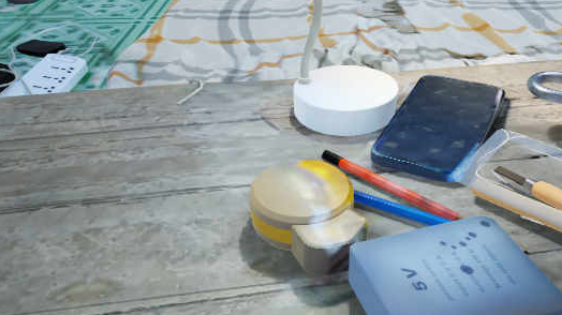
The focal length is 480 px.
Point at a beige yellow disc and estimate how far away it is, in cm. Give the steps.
Location: (314, 222)
Opposite edges: (283, 249), (341, 171)
Size in the image = √((341 − 283)² + (249 − 171)²) = 97 px
Actual size ≈ 6.6 cm
Distance = focal length × actual size ÷ size in the image = 480 × 6.6 ÷ 97 = 32.7 cm
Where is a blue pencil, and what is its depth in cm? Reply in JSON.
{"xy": [411, 212], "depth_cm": 33.3}
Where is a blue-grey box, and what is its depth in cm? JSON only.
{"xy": [481, 310], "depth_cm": 23.8}
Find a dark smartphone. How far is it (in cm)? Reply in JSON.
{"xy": [437, 147], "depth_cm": 39.8}
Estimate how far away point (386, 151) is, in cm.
39.3
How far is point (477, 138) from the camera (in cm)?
41.0
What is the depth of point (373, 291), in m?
0.250
